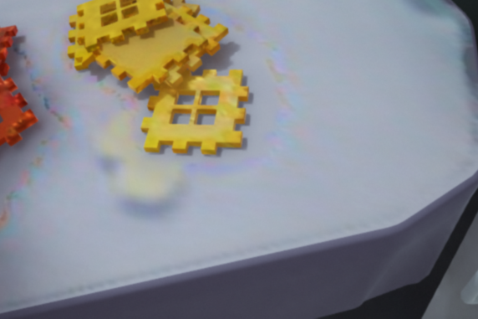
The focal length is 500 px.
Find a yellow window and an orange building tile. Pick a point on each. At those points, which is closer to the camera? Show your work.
Yellow window: pixel (226, 129), depth ~ 23.9 cm
Orange building tile: pixel (11, 110), depth ~ 26.5 cm
Compare the depths: 23.9 < 26.5
Closer to the camera: yellow window
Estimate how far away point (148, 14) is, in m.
0.273
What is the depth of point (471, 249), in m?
0.272
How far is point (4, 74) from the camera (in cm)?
29.3
